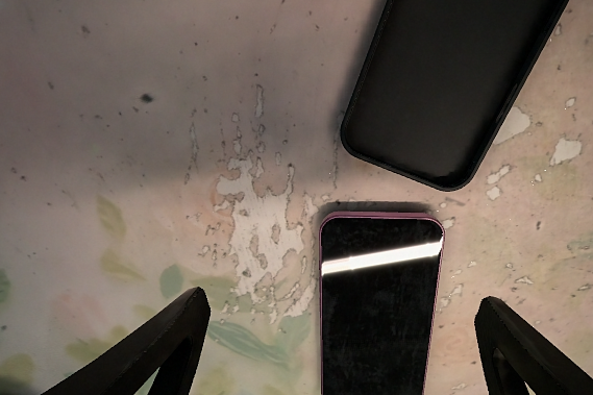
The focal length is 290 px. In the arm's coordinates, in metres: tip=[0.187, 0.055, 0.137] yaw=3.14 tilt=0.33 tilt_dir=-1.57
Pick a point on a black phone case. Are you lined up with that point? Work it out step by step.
Black phone case: at (469, 34)
Where the gripper would land: (343, 229)
Offset right in the picture ≈ 0.058 m
Offset up in the picture ≈ 0.099 m
Picture right, in the arm's axes = (cos(yaw), sin(yaw)) = (cos(3.14), sin(3.14)) = (-1.000, 0.002)
Picture up, in the arm's axes = (-sin(yaw), cos(yaw)) = (-0.002, -1.000)
Move = offset right · picture right + offset up · picture up = 0.058 · (-1.000, 0.002) + 0.099 · (-0.002, -1.000) = (-0.058, -0.099) m
Goal = tip + move = (0.187, 0.055) + (-0.058, -0.099) = (0.129, -0.044) m
Distance to move = √((-0.058)² + (-0.099)²) = 0.115 m
Lined up (within 0.02 m)? 0.115 ≥ 0.02, so no
